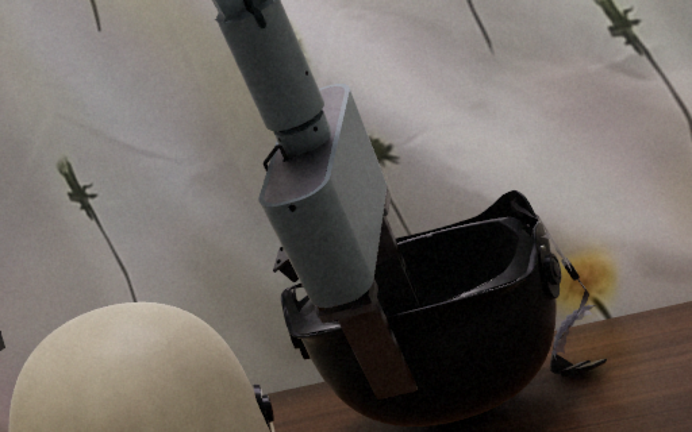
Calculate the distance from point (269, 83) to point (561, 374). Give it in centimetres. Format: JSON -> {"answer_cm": 39.8}
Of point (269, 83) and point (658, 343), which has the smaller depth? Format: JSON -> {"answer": "point (269, 83)"}
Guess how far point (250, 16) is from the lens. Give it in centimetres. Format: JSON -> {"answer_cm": 73.8}
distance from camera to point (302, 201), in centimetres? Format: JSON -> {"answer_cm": 73.5}
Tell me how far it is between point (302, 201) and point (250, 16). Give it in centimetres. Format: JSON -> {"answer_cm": 11.7}
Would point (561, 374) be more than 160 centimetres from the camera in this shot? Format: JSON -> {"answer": false}
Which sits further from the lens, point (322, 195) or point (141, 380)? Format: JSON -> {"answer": "point (141, 380)"}
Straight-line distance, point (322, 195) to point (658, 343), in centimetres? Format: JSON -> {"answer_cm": 42.1}
